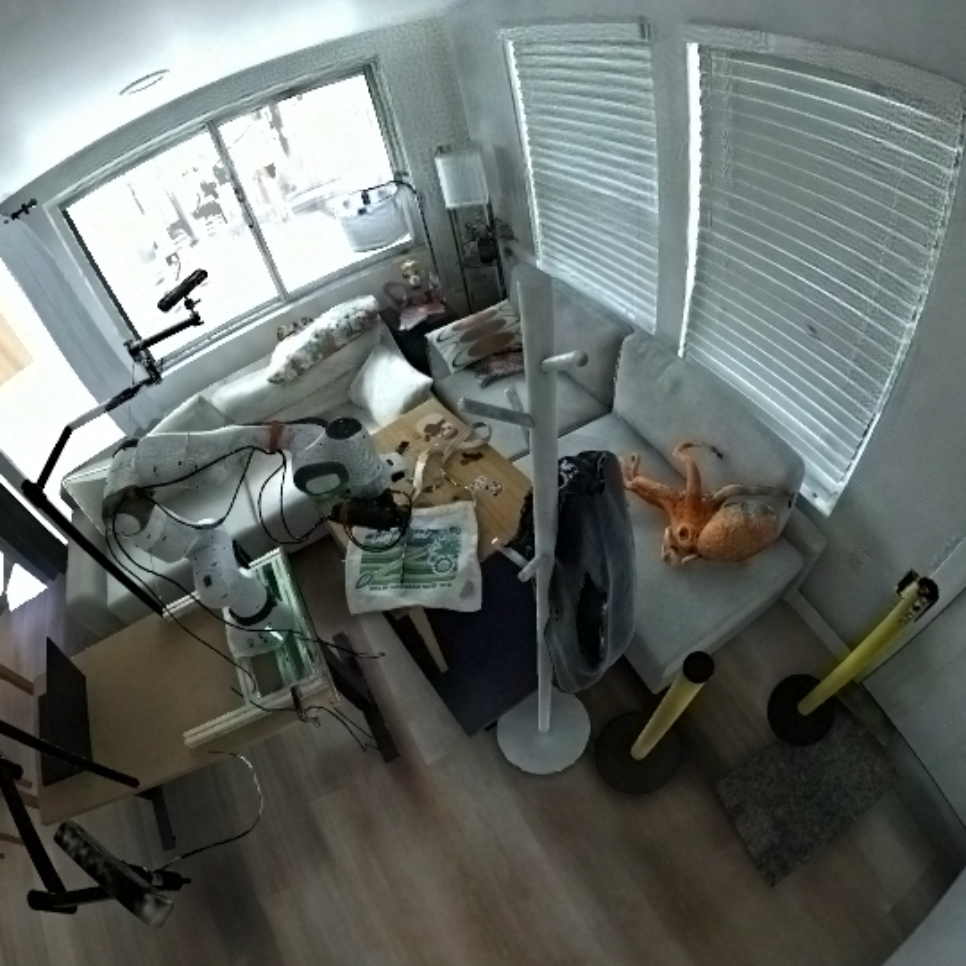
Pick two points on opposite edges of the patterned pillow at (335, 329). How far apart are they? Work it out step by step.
Physical size ≈ 68.0 cm
Edges: (266, 374), (377, 302)
Size in pixels = √((377 - 266)² + (374 - 302)²) = 132 px
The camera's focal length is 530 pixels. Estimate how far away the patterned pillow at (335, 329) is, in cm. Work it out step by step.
Distance from the camera = focal length × physical size / size in pixels = 530 × 68.0 / 132 = 273.0 cm
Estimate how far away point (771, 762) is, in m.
1.525
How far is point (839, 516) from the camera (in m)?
1.456
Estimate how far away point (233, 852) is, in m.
1.724
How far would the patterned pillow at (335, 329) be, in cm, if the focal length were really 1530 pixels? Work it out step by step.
Distance from the camera = focal length × physical size / size in pixels = 1530 × 68.0 / 132 = 788.2 cm
